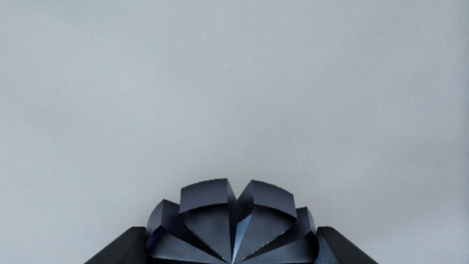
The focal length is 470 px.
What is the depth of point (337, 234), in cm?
8.5
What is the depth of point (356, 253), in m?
0.07
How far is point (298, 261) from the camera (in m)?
0.09
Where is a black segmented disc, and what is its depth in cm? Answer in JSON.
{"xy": [265, 256], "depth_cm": 8.8}
